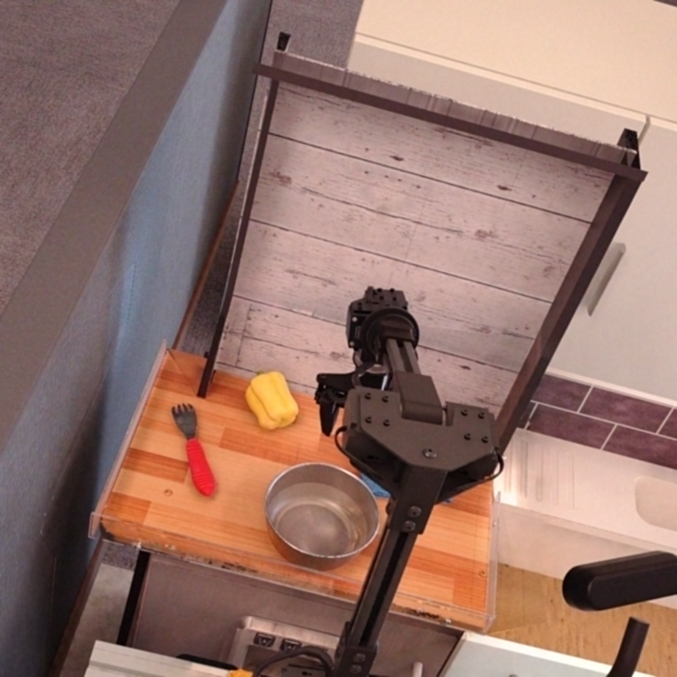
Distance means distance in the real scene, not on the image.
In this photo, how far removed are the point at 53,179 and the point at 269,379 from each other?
1.29 metres

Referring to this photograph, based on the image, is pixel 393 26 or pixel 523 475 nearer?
pixel 523 475

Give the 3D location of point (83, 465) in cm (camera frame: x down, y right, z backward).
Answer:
(15.4, -30.7, -132.0)

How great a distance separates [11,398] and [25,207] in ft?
4.72

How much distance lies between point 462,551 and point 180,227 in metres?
0.71

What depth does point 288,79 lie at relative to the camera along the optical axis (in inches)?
37.41

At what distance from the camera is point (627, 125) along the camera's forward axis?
1.61 meters

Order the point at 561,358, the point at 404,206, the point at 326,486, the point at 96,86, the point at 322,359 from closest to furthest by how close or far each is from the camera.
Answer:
the point at 404,206 < the point at 326,486 < the point at 322,359 < the point at 561,358 < the point at 96,86

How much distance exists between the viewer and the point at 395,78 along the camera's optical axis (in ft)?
5.30

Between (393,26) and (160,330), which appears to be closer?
(393,26)

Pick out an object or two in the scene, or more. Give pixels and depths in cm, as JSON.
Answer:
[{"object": "fork", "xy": [200, 482], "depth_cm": 113.7}, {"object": "silver metal bowl", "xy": [318, 503], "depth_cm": 116.4}, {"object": "yellow capsicum", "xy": [266, 389], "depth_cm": 121.2}]

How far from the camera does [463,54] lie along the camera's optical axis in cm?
161.5

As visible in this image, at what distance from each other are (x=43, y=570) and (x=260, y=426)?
0.29 meters

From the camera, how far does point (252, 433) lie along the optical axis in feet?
3.99

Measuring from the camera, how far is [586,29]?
5.797ft

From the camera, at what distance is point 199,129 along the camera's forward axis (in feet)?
5.13

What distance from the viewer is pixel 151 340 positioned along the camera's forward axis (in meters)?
1.66

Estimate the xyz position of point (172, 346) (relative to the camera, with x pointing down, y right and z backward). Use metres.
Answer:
(0.015, -0.300, -1.983)
